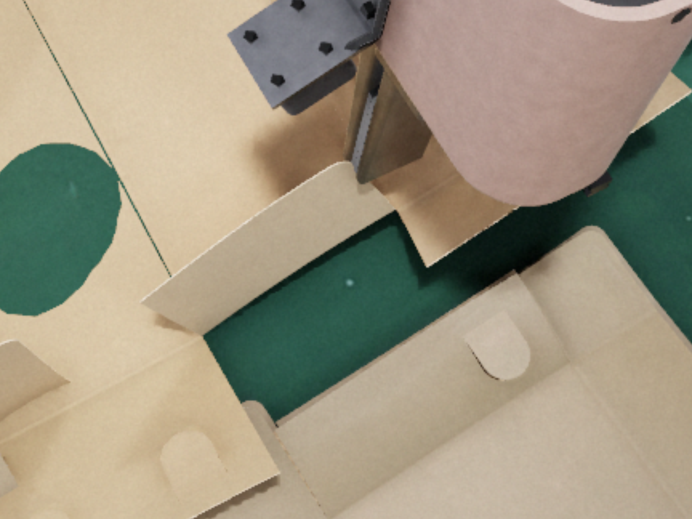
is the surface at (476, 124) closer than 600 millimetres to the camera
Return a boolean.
True
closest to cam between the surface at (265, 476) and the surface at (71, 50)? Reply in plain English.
Looking at the surface at (265, 476) and the surface at (71, 50), the camera sits closer to the surface at (265, 476).
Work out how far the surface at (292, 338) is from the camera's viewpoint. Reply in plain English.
Along the camera's viewing axis, the surface at (292, 338) is 574 millimetres out.
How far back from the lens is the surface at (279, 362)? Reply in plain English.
The surface at (279, 362) appears at a camera distance of 571 millimetres.
